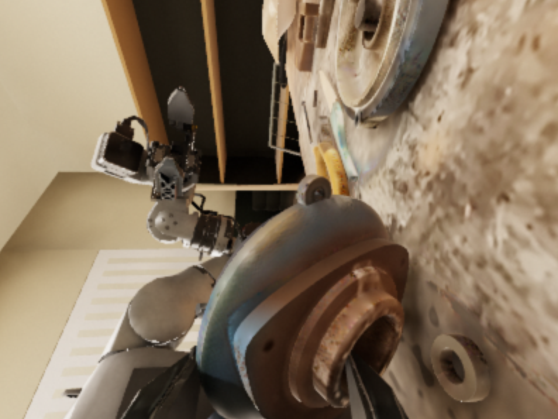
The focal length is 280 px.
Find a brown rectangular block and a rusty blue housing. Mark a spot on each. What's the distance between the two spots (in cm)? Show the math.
Brown rectangular block: at (306, 20), depth ≈ 35.3 cm
Rusty blue housing: at (285, 370), depth ≈ 8.9 cm
Difference across the image ≈ 29.5 cm
Depth difference = 35.3 − 8.9 = 26.4 cm
Straight-line distance = √(difference across the image² + depth difference²) = √(29.5² + 26.4²) = 39.6 cm
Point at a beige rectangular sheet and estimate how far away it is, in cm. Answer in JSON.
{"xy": [272, 23], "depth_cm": 47.6}
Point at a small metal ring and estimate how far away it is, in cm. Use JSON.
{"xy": [451, 381], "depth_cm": 10.5}
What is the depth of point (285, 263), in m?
0.088
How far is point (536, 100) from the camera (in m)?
0.081
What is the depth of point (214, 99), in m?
1.622
